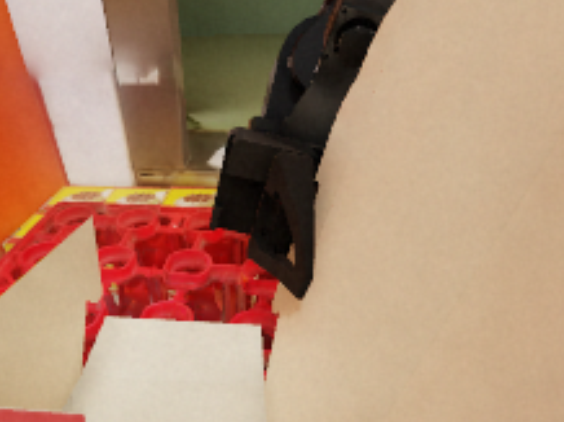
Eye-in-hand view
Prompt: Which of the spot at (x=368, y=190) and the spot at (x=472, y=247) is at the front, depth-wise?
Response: the spot at (x=472, y=247)

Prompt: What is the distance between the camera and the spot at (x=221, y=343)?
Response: 23.0 cm

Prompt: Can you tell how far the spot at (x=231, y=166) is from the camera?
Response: 23.0 cm

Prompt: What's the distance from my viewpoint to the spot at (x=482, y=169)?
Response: 8.9 cm

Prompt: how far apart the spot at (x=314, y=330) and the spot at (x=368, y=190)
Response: 5.5 cm

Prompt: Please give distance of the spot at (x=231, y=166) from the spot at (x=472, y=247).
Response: 16.5 cm

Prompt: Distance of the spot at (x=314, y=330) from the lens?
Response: 15.2 cm

